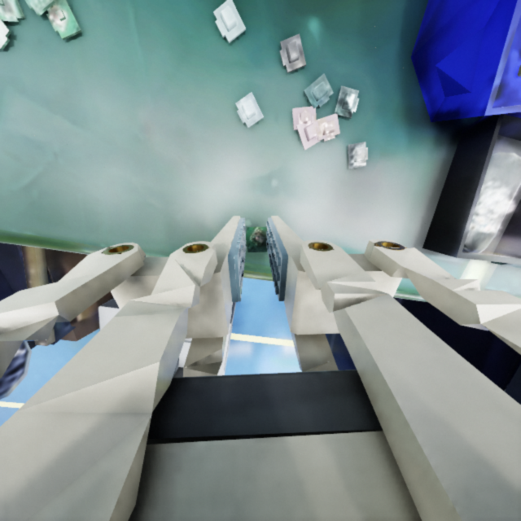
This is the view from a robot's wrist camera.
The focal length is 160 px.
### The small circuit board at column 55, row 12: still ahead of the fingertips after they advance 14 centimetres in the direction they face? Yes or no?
No

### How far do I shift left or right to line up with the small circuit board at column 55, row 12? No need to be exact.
Approximately 12 centimetres to the left.

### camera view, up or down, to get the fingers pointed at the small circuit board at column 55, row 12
In the picture, up.

